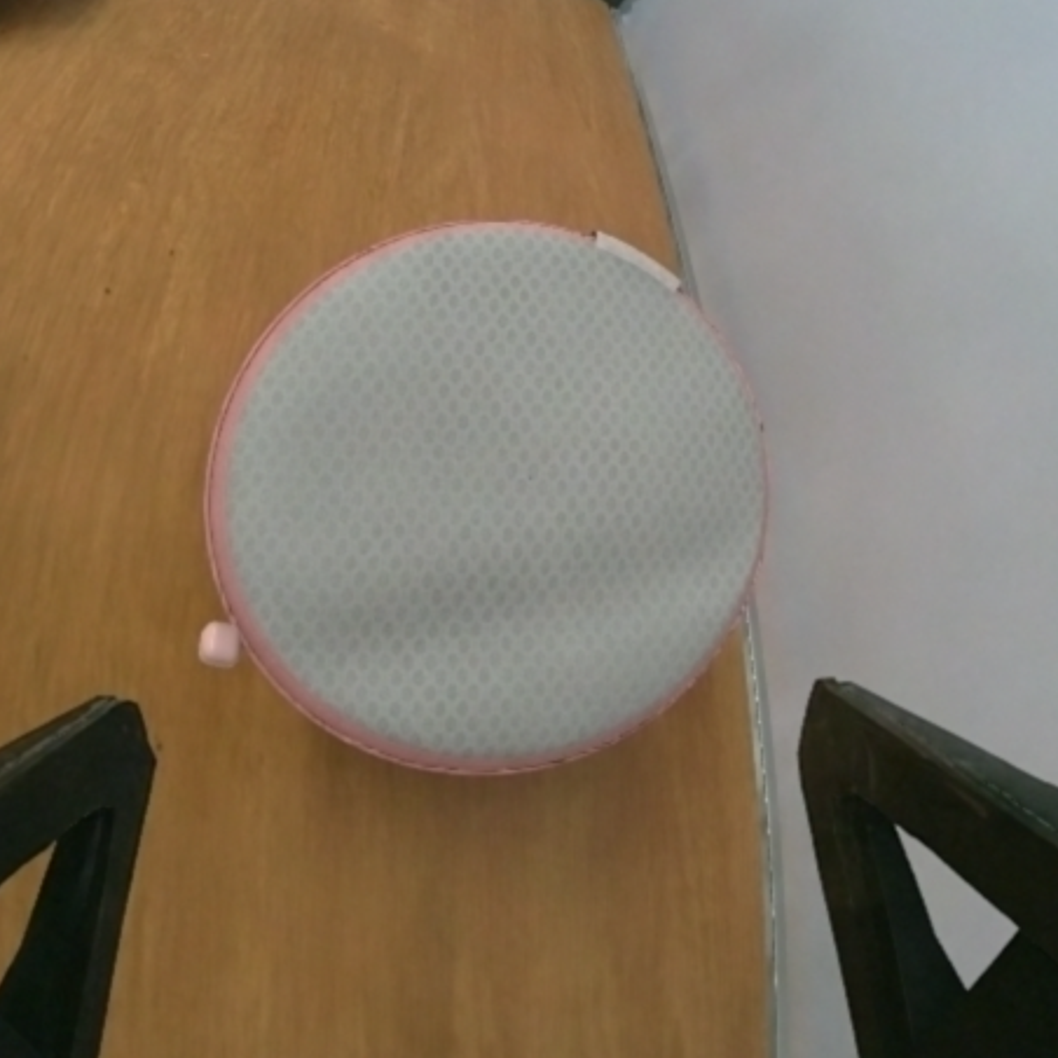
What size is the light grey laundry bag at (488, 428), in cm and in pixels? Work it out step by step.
Real size ~ 14.8 cm
Edge pixels: (478, 774), (495, 220)
Apparent size = sqrt((495 - 478)**2 + (774 - 220)**2) = 554 px
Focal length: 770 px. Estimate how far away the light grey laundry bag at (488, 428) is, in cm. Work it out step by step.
Depth = focal length * real size / apparent size = 770 * 14.8 / 554 = 20.6 cm
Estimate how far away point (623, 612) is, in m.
0.203
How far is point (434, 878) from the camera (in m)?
0.260
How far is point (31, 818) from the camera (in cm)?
6.9
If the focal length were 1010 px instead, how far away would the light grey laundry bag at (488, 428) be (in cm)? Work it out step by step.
Depth = focal length * real size / apparent size = 1010 * 14.8 / 554 = 27.0 cm
